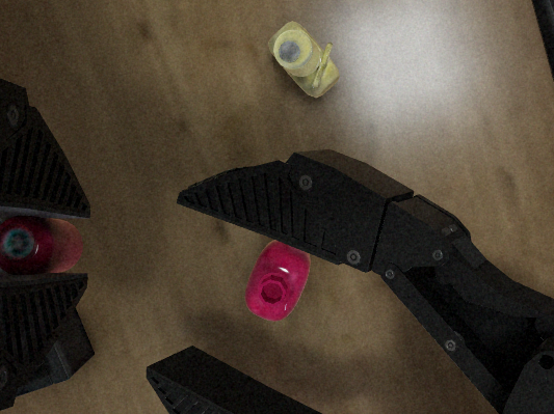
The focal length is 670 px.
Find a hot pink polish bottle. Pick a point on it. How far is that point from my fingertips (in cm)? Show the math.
Where the fingertips would meet: at (43, 245), depth ≈ 20.2 cm
Hot pink polish bottle: at (285, 275), depth ≈ 33.1 cm
Forward = object depth − fingertip depth = 33.1 − 20.2 = 12.9 cm
Right of the fingertips ≈ 6.6 cm
Down from the fingertips ≈ 2.2 cm
Distance = √(forward² + right² + down²) = √(12.9² + 6.6² + 2.2²) = 14.7 cm
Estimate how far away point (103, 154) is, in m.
0.365
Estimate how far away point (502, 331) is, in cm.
19.8
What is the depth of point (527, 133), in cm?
35.2
